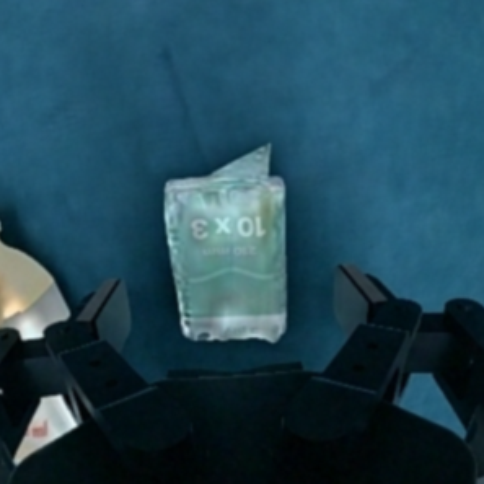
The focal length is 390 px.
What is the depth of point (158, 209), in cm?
18.3
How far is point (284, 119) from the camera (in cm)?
17.5
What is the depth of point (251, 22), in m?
0.166
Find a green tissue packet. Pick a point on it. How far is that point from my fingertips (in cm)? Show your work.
Where the fingertips would meet: pixel (230, 292), depth ≈ 15.0 cm
Green tissue packet: pixel (240, 281), depth ≈ 16.7 cm
Ahead = object depth - fingertip depth = 16.7 - 15.0 = 1.7 cm
Right of the fingertips ≈ 0.5 cm
Down from the fingertips ≈ -0.1 cm
Distance = sqrt(ahead^2 + right^2 + down^2) = sqrt(1.7^2 + 0.5^2 + (-0.1)^2) = 1.8 cm
